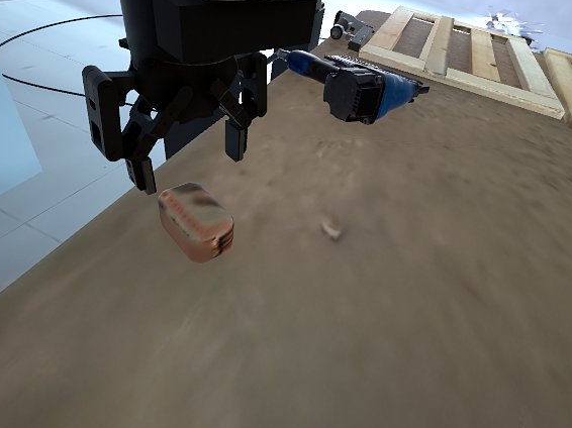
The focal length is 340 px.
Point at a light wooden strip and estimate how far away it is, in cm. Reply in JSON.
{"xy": [442, 40], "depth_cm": 110.4}
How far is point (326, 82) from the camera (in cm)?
62.4
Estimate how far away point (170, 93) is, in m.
0.244
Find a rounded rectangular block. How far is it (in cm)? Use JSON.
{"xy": [184, 214], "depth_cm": 33.1}
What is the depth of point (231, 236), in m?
0.355
